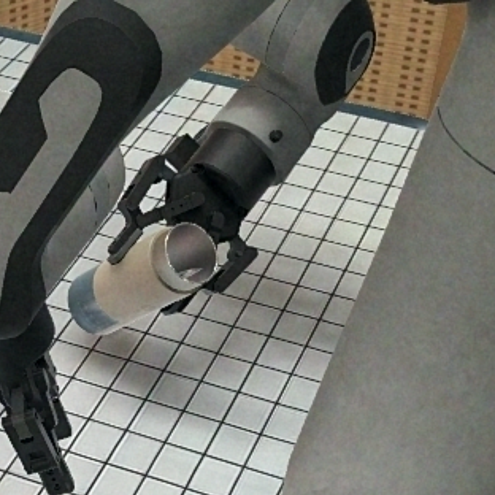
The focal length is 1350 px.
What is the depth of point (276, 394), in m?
1.286
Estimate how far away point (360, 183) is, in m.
1.577
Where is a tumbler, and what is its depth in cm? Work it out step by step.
Position in the image: (141, 273)
Edges: (128, 250), (157, 309)
Size in pixels = √((157 − 128)² + (309 − 250)²) = 66 px
True size ≈ 5.9 cm
Depth = focal length × true size ÷ size in pixels = 1350 × 5.9 ÷ 66 = 120.7 cm
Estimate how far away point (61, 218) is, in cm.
75.2
